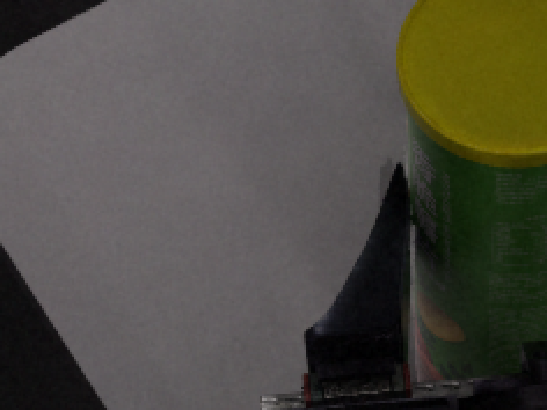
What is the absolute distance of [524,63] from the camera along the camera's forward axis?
0.902 meters

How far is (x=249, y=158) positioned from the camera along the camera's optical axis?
113.3 centimetres

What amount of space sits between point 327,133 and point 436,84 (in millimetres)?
238

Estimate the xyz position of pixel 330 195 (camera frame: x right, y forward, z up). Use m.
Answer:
(0.021, 1.124, 0.003)

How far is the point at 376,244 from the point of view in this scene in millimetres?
951

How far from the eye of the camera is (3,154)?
3.735 feet

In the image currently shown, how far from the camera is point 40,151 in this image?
3.735ft

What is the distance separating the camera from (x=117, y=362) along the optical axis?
43.09 inches

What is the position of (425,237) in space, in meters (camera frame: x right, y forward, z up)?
(0.048, 0.961, -0.010)

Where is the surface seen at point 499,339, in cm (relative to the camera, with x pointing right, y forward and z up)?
(7.2, 98.4, -4.3)

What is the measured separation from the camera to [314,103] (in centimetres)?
114.4

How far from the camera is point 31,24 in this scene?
6.413 feet

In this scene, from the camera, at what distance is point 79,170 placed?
1.134 m
